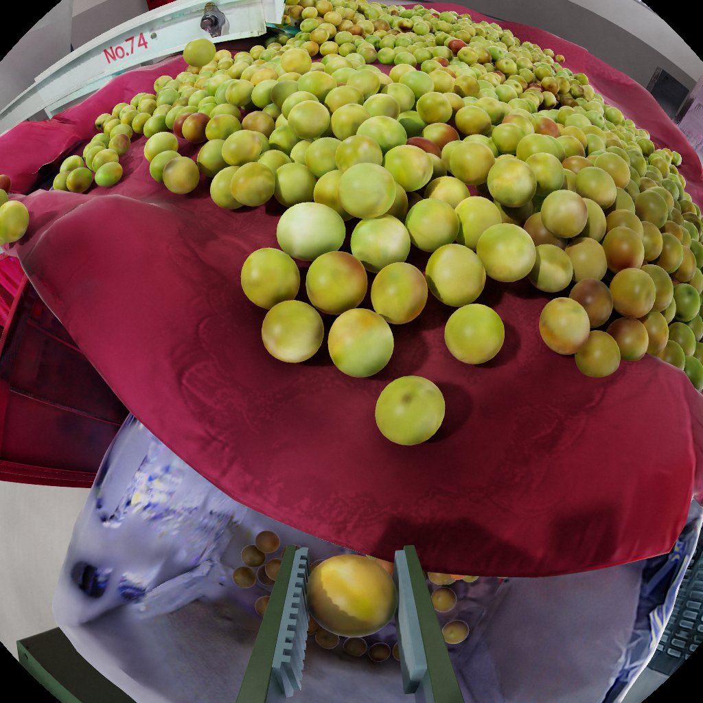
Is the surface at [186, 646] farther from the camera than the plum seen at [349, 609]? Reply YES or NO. YES
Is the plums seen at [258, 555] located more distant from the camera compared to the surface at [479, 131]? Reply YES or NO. YES
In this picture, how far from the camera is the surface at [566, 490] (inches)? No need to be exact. 4in
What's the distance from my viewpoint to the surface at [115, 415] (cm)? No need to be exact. 44cm
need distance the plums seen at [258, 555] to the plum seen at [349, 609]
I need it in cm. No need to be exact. 35cm
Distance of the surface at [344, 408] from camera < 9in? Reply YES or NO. YES
